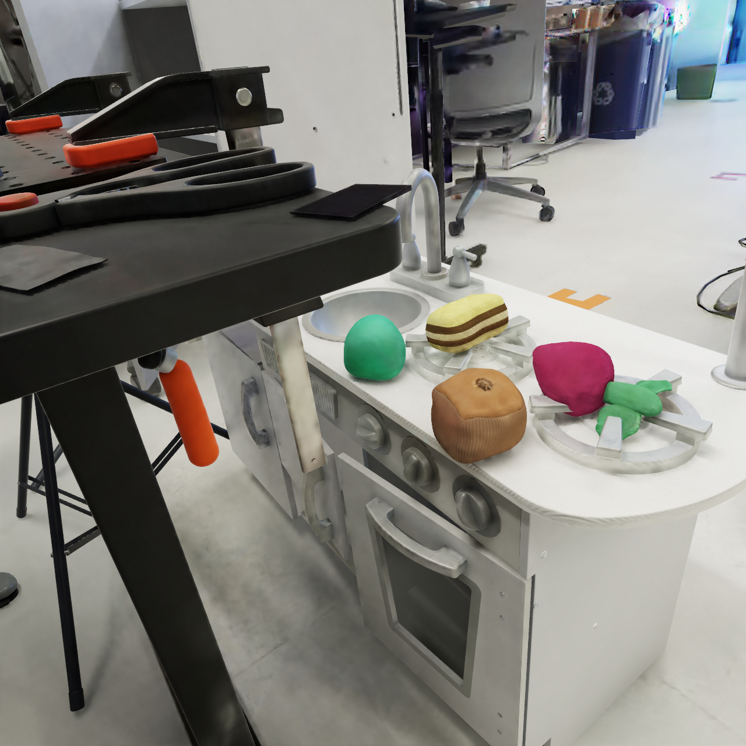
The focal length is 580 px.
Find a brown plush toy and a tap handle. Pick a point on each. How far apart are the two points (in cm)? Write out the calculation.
Brown plush toy: pixel (470, 432), depth ≈ 43.7 cm
Tap handle: pixel (457, 261), depth ≈ 73.9 cm
Difference across the image ≈ 19.0 cm
Depth difference = 73.9 − 43.7 = 30.2 cm
Distance = √(difference across the image² + depth difference²) = √(19.0² + 30.2²) = 35.7 cm
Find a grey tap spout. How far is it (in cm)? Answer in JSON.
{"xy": [417, 180], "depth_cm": 68.5}
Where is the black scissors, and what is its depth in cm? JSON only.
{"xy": [28, 213], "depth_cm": 20.5}
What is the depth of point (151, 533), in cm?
46.5
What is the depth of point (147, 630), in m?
0.499
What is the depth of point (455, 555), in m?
0.532
